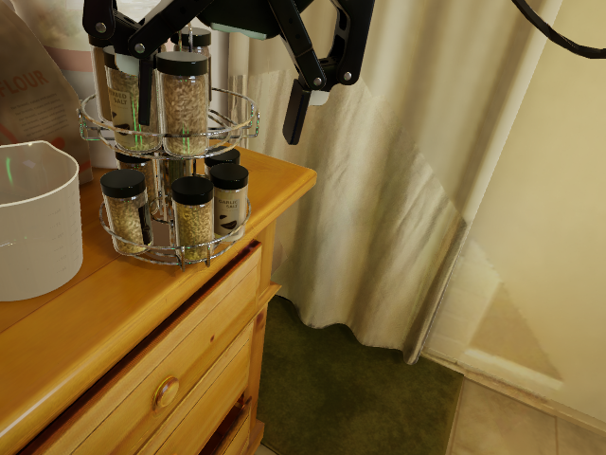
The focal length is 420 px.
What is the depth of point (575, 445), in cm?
134.2
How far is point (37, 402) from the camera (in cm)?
34.3
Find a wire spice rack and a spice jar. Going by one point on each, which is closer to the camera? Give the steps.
Wire spice rack: pixel (165, 236), depth: about 52.7 cm
Spice jar: pixel (175, 105), depth: about 37.4 cm
Depths: 37.4 < 52.7
Closer to the camera: spice jar
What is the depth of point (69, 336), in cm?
39.3
